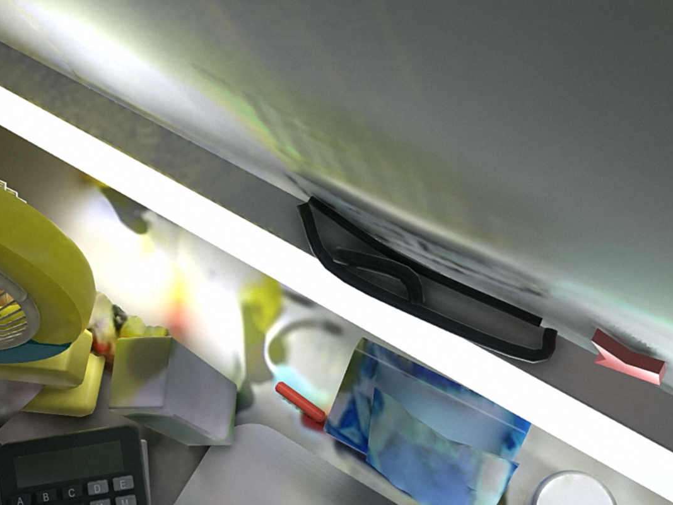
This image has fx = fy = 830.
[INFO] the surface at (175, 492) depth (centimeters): 68.7
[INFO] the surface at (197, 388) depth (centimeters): 61.8
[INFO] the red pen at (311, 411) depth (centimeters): 69.1
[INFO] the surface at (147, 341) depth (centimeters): 57.8
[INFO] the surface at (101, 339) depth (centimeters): 70.2
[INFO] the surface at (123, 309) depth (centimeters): 75.1
